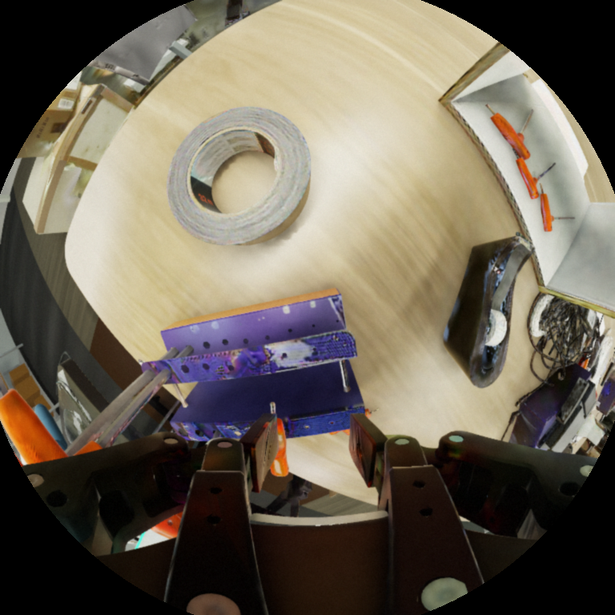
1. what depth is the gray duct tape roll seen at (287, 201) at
6.2 inches
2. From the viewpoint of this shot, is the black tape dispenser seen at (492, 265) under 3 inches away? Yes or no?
no
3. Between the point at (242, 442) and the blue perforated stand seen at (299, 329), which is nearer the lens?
the point at (242, 442)
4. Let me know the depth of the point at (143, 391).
5.1 inches
